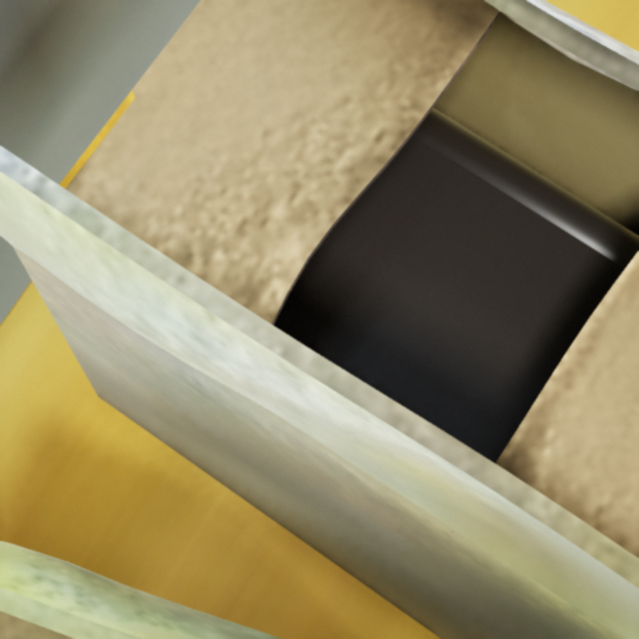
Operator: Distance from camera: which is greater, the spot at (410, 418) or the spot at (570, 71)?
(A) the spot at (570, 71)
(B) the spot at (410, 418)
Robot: A
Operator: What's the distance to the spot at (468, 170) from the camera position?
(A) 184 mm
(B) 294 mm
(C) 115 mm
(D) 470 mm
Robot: D
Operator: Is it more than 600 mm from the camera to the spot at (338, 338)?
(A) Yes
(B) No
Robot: B
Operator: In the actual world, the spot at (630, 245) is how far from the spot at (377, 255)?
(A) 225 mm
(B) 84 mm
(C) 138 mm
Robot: B
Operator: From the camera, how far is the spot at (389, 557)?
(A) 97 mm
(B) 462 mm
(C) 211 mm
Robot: B
